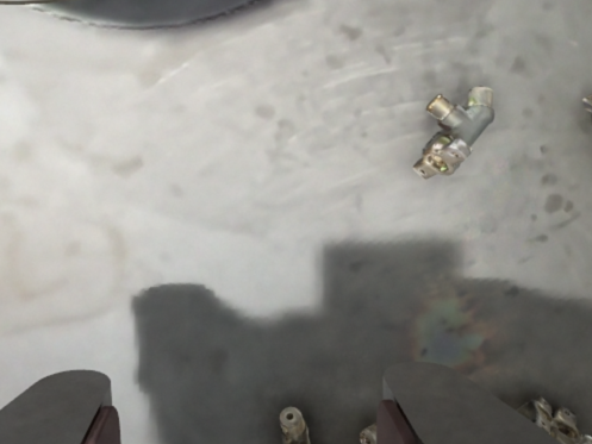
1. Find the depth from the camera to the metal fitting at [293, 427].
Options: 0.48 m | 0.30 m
0.30 m
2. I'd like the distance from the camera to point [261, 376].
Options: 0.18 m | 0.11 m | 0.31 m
0.31 m
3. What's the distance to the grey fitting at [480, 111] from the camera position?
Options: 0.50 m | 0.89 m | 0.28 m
0.28 m
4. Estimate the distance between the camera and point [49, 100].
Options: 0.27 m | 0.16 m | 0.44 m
0.27 m
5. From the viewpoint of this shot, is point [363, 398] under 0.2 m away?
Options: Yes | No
No
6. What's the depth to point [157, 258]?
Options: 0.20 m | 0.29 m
0.29 m
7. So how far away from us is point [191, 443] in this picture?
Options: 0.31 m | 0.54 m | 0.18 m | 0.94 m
0.31 m
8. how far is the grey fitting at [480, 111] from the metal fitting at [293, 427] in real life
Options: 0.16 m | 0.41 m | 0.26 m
0.16 m
